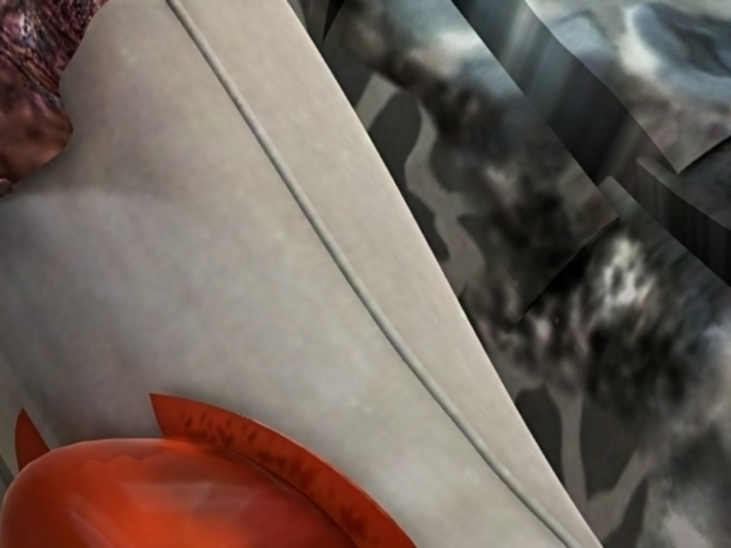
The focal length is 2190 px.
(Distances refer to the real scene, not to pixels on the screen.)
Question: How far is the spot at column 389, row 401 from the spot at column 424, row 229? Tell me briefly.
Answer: About 34.5 cm apart.

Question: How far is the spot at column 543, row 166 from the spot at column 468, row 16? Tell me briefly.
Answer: About 11.8 cm apart.

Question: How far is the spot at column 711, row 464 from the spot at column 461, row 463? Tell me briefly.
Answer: About 23.9 cm apart.

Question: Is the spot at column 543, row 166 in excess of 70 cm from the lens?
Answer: yes

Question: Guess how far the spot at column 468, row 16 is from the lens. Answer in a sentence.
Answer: It's about 112.5 cm away.

